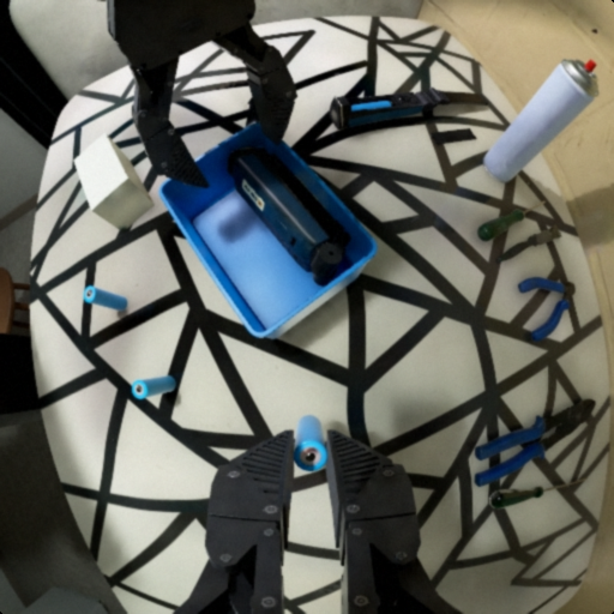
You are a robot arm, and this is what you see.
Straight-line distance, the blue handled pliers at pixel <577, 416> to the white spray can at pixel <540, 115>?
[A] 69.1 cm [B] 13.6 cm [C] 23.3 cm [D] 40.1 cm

D

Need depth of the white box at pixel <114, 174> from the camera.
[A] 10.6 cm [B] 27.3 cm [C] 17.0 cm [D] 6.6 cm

B

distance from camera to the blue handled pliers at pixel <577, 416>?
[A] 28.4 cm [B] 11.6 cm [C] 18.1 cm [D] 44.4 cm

A

